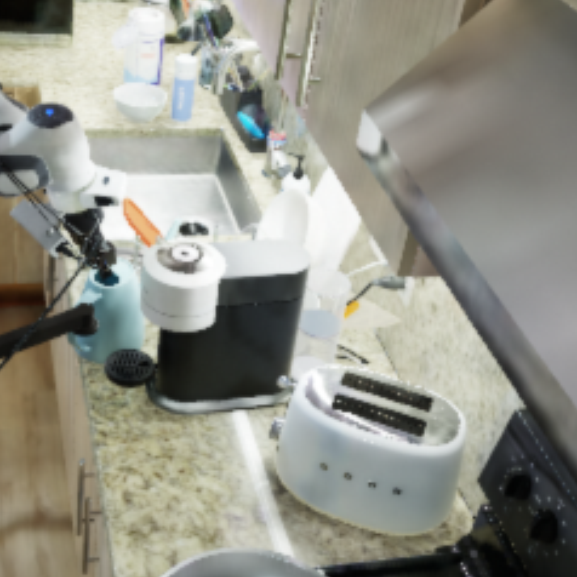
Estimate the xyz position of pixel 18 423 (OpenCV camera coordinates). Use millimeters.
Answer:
(-794, 394, 2944)

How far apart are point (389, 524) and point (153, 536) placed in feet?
1.219

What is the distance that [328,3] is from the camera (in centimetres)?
140.3

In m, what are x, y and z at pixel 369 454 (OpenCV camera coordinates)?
(0.121, 0.252, 1.585)

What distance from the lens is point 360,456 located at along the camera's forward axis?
1.592 meters

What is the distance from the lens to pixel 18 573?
2.538 m

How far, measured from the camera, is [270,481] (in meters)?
1.733

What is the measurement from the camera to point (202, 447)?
1.771 meters

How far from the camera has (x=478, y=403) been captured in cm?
170.2

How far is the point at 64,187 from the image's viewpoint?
159.6 cm

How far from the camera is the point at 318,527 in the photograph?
1671 millimetres
